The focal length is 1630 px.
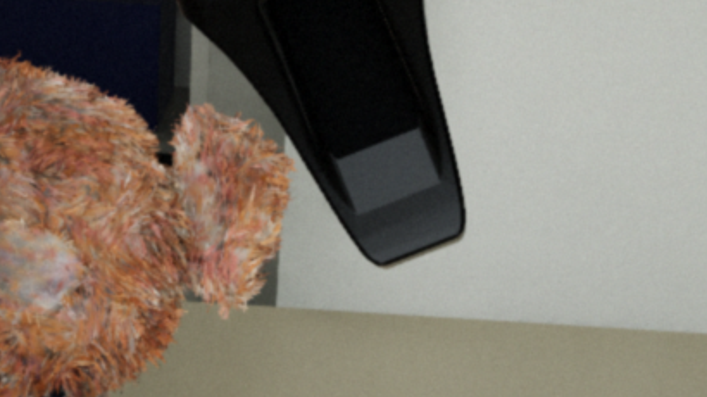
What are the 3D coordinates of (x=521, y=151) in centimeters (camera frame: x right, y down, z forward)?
(7.7, -2.2, 74.7)

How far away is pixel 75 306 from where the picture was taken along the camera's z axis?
390 millimetres

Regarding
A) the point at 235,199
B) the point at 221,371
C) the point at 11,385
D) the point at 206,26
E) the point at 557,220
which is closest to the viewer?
the point at 206,26

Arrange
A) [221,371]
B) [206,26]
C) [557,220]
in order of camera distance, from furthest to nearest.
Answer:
[557,220] → [221,371] → [206,26]

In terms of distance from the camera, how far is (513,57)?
2.404ft

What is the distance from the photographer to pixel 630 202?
0.76m

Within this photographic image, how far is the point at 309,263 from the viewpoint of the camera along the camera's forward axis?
2.511ft

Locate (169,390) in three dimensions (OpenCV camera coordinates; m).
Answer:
(-0.076, 0.080, 0.678)

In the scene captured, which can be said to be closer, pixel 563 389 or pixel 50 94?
pixel 50 94

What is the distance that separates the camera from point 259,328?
744 millimetres

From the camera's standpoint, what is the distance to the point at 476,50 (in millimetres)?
732

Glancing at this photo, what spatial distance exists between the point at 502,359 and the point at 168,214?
34.2 centimetres

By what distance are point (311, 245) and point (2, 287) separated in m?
0.38

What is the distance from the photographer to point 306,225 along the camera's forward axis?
75.9cm

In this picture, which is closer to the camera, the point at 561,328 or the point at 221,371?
the point at 221,371

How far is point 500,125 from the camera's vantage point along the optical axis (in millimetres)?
743

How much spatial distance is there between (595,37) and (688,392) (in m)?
0.16

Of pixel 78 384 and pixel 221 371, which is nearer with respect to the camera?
pixel 78 384

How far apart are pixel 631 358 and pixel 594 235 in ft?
0.20

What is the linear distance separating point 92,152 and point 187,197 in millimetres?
31

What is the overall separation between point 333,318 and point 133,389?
0.12 metres

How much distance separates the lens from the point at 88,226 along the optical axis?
1.289ft

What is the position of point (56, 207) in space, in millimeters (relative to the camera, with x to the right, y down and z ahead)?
(-71, 2, 391)
